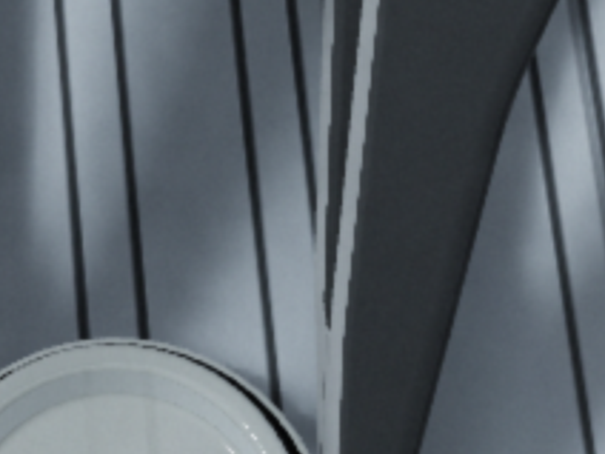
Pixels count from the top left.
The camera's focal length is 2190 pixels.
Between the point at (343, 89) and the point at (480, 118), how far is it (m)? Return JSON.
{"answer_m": 0.03}
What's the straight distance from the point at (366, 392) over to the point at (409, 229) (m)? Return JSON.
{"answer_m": 0.01}
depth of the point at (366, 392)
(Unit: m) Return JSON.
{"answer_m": 0.13}
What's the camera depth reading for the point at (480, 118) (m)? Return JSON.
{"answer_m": 0.12}
